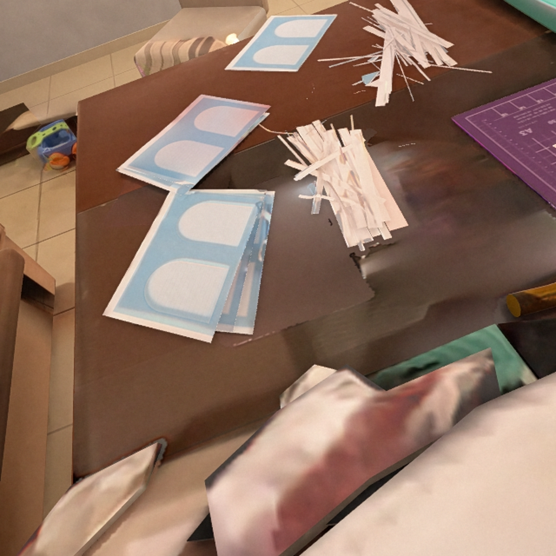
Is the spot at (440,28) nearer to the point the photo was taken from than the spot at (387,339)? Nope
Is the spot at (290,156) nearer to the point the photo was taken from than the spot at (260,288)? Nope
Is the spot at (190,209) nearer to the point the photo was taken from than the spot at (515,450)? Nope
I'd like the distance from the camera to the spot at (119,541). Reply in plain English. From the lens, the spot at (119,541) is about 31.8 cm away.
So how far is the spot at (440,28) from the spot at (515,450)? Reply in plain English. The distance of the spot at (440,28) from the spot at (515,450) is about 71.7 cm.
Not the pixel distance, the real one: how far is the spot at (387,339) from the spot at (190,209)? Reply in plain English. Going straight from the spot at (387,339) to the spot at (190,209) covers 30.9 cm.
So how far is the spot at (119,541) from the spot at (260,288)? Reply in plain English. The direct distance between the spot at (119,541) and the spot at (260,288) works out to 26.1 cm.
